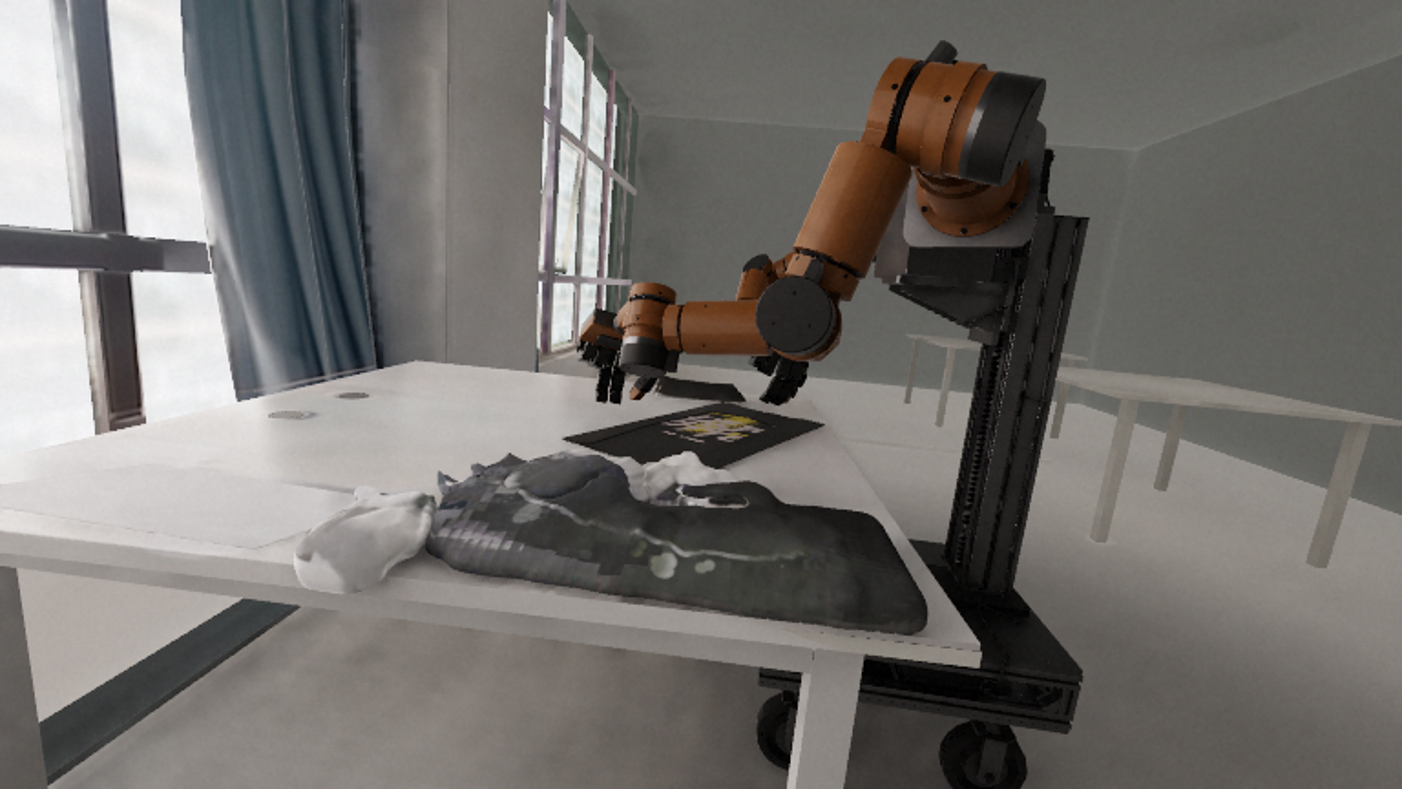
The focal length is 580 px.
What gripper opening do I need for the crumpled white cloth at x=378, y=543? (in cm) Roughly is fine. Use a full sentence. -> To fit around the crumpled white cloth at x=378, y=543, the fingers should spread 8cm.
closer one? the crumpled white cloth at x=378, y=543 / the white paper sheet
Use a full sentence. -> Of the two, the crumpled white cloth at x=378, y=543 and the white paper sheet, the one nearest the camera is the crumpled white cloth.
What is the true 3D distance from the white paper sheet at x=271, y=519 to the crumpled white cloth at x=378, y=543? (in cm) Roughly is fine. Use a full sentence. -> Taking depth into account, the white paper sheet at x=271, y=519 and the crumpled white cloth at x=378, y=543 are 21cm apart.
